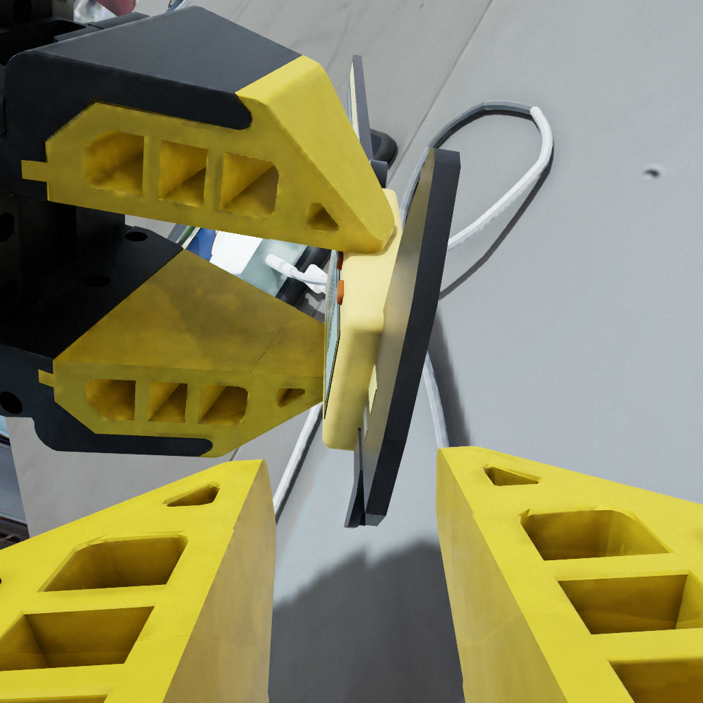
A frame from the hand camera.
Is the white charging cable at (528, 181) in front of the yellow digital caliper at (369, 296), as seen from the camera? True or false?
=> false
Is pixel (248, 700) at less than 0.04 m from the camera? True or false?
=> false
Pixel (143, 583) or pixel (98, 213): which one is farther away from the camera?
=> My answer is pixel (98, 213).
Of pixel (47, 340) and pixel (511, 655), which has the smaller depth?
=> That's pixel (511, 655).
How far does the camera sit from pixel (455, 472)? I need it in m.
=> 0.084 m, roughly.
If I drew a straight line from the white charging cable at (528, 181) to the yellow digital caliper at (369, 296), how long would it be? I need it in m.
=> Looks like 0.181 m.
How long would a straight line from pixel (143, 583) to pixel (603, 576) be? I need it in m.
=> Around 0.046 m, point to point.
